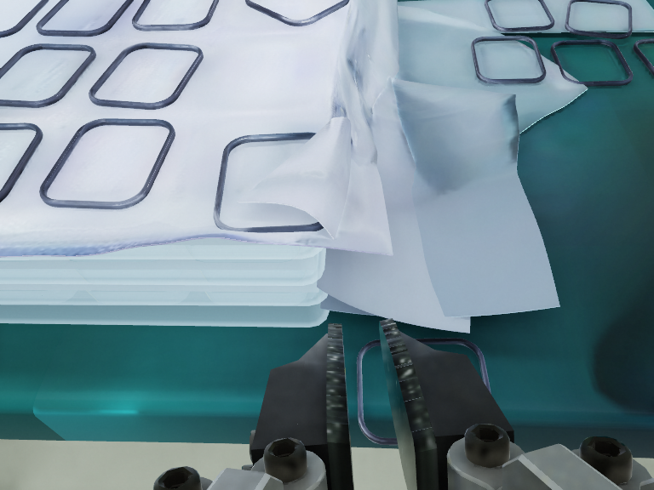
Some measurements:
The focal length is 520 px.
Q1. What is the depth value of the white paper strip at pixel (466, 8)? (in centimeters) Digits only.
A1. 33

Q2. Compare point (250, 241) with point (375, 221): which one is closer to the camera?
A2. point (250, 241)

Q3. Camera-to-dark frame ring at pixel (360, 405) range? (in centimeters) Digits only.
A3. 17

